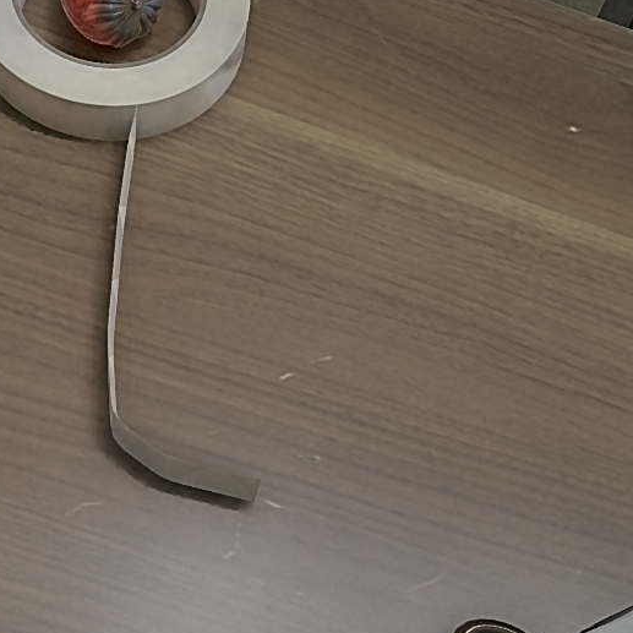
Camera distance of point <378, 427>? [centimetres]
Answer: Around 52.3 cm
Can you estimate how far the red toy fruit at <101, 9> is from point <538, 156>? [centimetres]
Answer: Around 19.4 cm
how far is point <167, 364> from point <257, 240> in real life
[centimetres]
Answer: Around 6.8 cm
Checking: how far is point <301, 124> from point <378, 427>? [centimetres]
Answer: Around 14.2 cm
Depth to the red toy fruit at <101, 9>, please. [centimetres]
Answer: Around 55.8 cm
